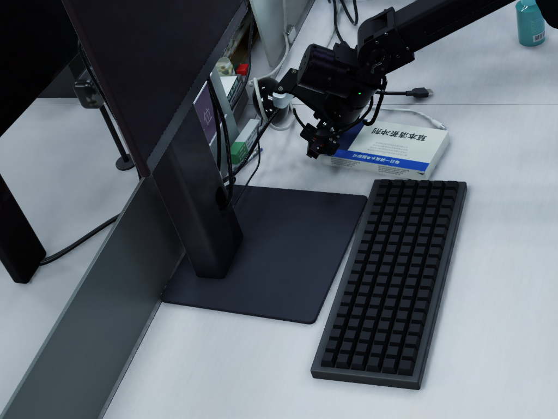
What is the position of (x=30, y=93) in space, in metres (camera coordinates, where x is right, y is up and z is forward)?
(-0.389, 0.181, 1.437)

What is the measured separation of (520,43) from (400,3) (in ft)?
0.955

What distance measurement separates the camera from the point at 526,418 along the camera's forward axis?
1.056 metres

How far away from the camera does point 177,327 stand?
1294 mm

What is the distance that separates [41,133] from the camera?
68.75 inches

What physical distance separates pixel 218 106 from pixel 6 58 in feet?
1.141

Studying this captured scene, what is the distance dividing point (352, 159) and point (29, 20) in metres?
0.543

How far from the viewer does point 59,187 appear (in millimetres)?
1607

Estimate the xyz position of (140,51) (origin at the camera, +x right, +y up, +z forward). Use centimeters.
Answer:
(-16.1, 18.3, 106.8)

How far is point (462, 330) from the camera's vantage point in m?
1.170

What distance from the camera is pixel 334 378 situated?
3.786ft

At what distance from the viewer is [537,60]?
153.9 centimetres

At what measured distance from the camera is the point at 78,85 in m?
1.471

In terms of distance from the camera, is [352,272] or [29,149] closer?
[352,272]

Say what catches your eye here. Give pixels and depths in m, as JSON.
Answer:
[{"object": "keyboard", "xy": [410, 261], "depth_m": 1.251}, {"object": "teal spray bottle", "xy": [526, 30], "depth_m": 1.550}, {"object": "black cable", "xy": [226, 142], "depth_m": 1.302}]

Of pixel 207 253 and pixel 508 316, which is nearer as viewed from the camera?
pixel 508 316

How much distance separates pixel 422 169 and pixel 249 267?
0.299 meters

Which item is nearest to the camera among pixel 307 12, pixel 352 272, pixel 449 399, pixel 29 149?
pixel 449 399
